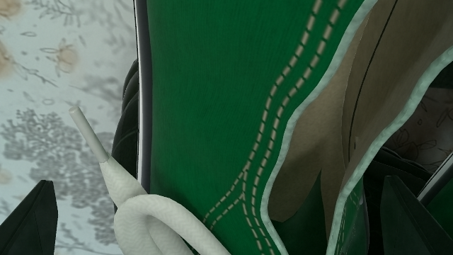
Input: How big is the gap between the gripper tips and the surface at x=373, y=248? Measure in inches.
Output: around 5.9 inches
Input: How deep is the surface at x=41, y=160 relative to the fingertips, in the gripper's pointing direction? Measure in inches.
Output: around 7.3 inches
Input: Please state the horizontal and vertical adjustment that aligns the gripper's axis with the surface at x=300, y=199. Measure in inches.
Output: right: 1.1 inches / down: 0.8 inches
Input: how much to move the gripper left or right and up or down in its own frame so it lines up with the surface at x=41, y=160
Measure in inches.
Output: left: 4.7 inches / down: 3.5 inches
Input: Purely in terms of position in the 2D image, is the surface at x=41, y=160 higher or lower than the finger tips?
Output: higher
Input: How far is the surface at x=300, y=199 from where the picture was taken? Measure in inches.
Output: around 7.7 inches
